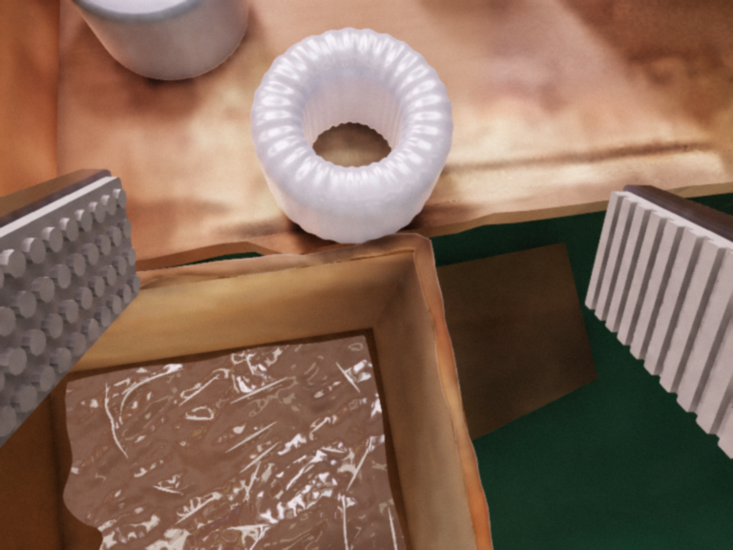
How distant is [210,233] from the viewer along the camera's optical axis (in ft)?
0.615

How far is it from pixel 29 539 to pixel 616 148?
487 mm

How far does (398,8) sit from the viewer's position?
0.210 metres

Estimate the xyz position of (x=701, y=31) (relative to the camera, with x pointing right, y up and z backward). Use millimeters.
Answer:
(144, 105, -214)

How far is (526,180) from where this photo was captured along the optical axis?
0.197m

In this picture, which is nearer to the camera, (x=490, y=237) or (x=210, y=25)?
(x=210, y=25)

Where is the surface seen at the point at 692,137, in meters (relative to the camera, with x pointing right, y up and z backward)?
(0.134, 0.057, -0.204)

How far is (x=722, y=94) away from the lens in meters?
0.208

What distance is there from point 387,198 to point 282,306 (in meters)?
0.128

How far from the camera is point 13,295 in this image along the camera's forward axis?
0.057m

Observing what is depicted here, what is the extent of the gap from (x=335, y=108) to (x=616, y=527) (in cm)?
95.6

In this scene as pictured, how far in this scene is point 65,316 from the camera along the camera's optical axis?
66 mm

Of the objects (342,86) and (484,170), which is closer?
(342,86)

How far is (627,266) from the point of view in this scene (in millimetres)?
80

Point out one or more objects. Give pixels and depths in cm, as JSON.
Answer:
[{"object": "white ribbed ring", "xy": [363, 63], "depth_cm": 15.8}]

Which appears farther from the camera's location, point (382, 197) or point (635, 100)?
point (635, 100)

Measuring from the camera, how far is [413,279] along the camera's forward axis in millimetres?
199

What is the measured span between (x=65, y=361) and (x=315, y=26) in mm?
182
